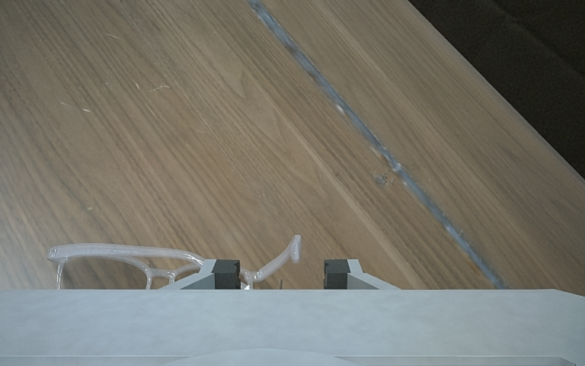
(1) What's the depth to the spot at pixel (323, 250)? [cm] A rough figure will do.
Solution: ~39 cm
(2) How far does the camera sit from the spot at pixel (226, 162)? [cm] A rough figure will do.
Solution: ~40 cm
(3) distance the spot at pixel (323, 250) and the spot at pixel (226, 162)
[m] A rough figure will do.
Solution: ~0.11 m
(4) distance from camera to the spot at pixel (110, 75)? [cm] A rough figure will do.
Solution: ~41 cm
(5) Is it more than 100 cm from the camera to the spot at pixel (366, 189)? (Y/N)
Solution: N
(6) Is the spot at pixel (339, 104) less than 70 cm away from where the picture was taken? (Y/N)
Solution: Y
